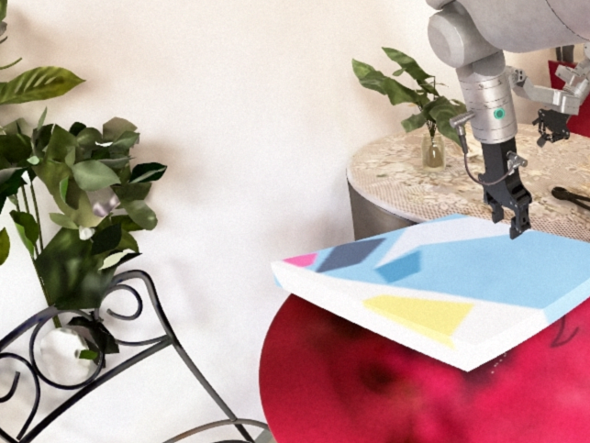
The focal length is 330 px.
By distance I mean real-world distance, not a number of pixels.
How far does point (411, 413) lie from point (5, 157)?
0.594 m

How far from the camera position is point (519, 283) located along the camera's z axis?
354 mm

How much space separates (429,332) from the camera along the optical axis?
1.092 ft

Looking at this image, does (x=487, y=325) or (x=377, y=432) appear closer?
(x=377, y=432)

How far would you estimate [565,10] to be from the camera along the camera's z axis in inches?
4.15

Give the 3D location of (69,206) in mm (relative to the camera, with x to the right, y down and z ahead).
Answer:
(-258, -17, 311)

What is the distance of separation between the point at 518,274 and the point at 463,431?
22.4cm

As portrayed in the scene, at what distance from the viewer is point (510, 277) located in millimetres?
370

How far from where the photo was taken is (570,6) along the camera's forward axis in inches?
3.93

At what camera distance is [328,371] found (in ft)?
1.228

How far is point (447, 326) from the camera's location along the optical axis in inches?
12.86

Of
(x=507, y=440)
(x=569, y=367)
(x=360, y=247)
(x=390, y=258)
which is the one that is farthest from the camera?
(x=360, y=247)

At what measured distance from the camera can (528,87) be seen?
0.283 meters

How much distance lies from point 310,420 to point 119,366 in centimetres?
38.4

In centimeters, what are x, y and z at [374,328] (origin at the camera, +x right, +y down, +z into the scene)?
(10.4, 13.9, 40.0)

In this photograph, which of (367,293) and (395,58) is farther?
(395,58)

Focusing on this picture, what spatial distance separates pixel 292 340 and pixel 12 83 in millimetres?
548

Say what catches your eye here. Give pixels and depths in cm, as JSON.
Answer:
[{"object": "black pliers", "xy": [556, 191], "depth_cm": 60.9}, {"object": "flat box", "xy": [447, 313], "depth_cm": 34.6}, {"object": "glass jar", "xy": [428, 150], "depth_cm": 87.6}, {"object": "leafy plant cutting", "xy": [400, 93], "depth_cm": 81.6}]
